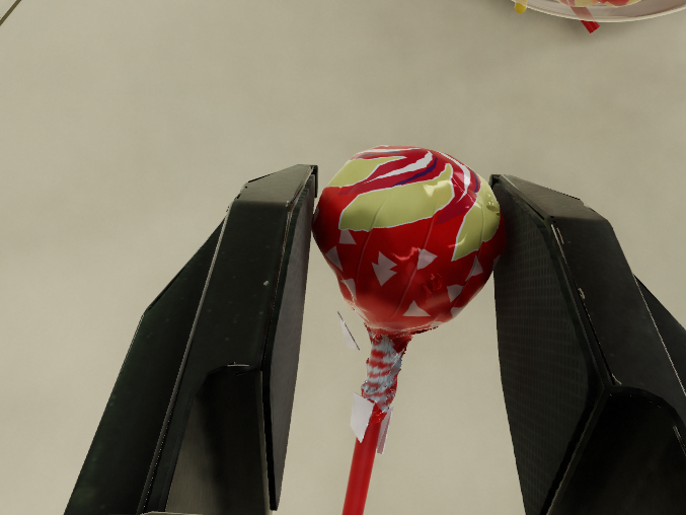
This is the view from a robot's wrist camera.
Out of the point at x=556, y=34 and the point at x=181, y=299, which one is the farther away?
the point at x=556, y=34
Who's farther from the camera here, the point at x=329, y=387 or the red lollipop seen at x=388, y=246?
the point at x=329, y=387
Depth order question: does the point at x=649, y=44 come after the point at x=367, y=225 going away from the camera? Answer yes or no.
yes
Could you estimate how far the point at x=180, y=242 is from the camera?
7.8 inches
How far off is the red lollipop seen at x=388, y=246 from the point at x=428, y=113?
5.2 inches
